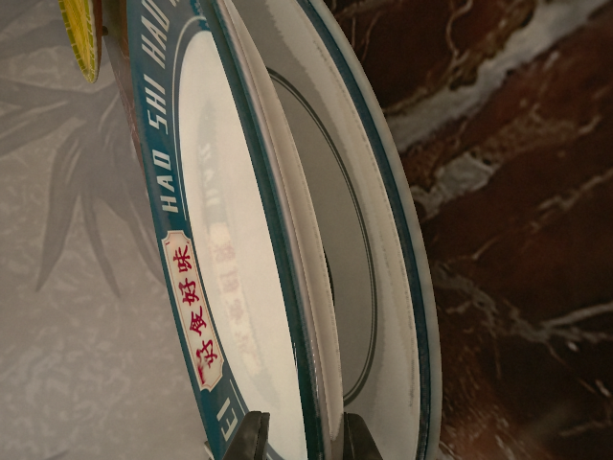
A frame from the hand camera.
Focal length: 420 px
Comparing how far the yellow round plate at (80, 37) and pixel (240, 294) are from the camera, the nearer is pixel (240, 294).
Comparing how far pixel (212, 61) and pixel (484, 18) are from the camera, the nearer is pixel (484, 18).
Comparing how far pixel (253, 26) and pixel (572, 357) are from the camera, the nearer is pixel (572, 357).
Comparing how far pixel (522, 187) and pixel (248, 225) are from the camera, the nearer is pixel (522, 187).
